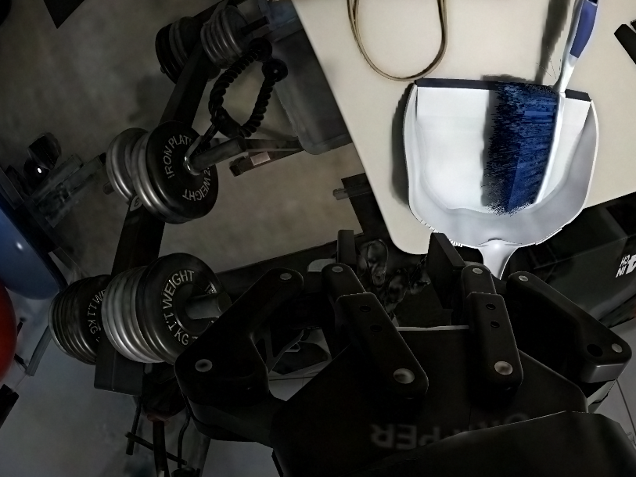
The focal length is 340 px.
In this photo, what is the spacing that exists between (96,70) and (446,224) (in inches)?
61.30

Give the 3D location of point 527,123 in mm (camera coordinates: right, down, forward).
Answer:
(216, -117, 289)

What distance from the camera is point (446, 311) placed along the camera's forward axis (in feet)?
6.197

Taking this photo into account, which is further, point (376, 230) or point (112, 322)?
point (376, 230)

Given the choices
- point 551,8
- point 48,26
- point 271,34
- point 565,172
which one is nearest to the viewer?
point 551,8

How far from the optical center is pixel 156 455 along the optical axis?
4.329ft

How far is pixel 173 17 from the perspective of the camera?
39.91 inches

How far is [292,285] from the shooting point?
11.3cm

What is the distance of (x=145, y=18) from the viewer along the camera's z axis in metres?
1.013

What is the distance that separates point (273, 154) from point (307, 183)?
8.94 inches

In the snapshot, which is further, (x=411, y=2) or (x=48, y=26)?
(x=48, y=26)

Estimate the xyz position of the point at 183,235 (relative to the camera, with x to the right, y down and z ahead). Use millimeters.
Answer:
(-725, -10, 1728)

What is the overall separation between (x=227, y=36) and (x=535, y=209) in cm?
71.0

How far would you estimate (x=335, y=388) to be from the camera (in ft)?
0.248

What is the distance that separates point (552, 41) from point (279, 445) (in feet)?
1.410

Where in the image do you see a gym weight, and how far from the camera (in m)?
(168, 160), 0.461 m

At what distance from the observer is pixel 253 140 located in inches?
35.10

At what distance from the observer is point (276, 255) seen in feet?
5.704
